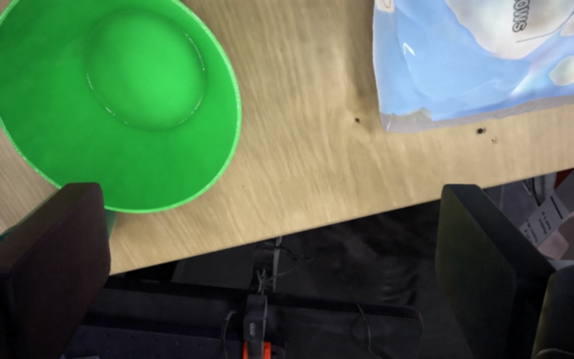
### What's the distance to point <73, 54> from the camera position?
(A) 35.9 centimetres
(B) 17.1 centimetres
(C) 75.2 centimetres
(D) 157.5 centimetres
A

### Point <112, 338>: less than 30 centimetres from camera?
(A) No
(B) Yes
A

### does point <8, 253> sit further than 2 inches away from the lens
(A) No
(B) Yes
B

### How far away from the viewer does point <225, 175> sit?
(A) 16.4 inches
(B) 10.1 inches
A

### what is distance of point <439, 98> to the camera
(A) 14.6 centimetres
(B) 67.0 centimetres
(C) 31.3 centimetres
C

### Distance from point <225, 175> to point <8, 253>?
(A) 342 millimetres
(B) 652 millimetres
A

